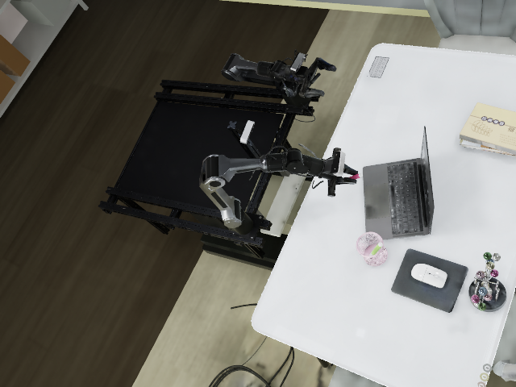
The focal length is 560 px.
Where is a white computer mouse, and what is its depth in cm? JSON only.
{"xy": [439, 279], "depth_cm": 172.8}
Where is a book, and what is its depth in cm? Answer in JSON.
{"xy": [466, 143], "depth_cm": 188.7}
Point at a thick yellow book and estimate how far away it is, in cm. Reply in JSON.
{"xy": [502, 125], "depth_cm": 183.7}
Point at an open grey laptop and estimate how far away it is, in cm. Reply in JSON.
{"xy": [408, 205], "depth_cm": 189.1}
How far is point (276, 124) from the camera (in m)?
2.331
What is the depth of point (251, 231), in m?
2.095
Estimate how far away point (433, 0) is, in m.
2.350
